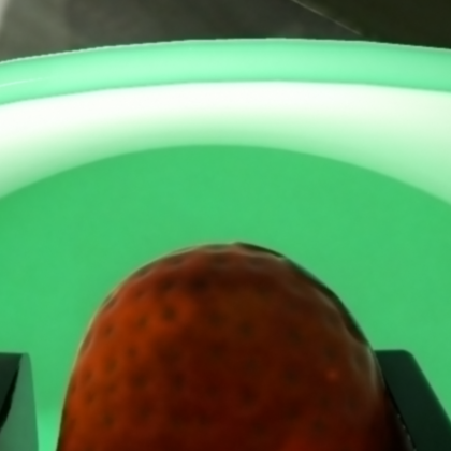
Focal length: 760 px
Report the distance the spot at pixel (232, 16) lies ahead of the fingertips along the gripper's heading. about 0.6 inches
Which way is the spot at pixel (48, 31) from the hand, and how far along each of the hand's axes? 0.9 inches left, 2.2 inches up and 0.6 inches forward
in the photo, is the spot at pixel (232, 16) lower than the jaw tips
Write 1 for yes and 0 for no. 0
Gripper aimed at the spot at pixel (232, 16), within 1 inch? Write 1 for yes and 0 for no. 0
